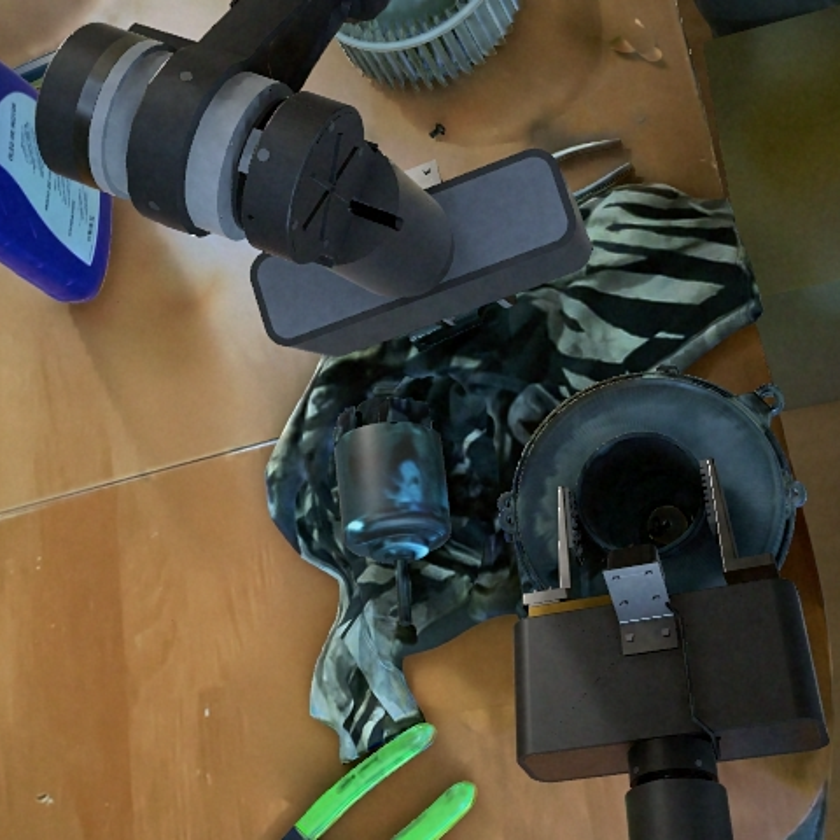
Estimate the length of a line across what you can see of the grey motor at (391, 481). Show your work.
Real span ≈ 14.0 cm
Edges: (383, 395), (406, 626)
Apparent span = √((406 − 383)² + (626 − 395)²) = 232 px
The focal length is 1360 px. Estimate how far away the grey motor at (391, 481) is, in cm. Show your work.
Distance = focal length × real span / apparent span = 1360 × 14.0 / 232 = 82.1 cm
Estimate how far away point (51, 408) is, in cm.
101.6
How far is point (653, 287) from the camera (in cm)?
86.7
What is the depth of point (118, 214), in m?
1.054
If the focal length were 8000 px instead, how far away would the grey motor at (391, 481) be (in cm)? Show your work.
Distance = focal length × real span / apparent span = 8000 × 14.0 / 232 = 482.8 cm
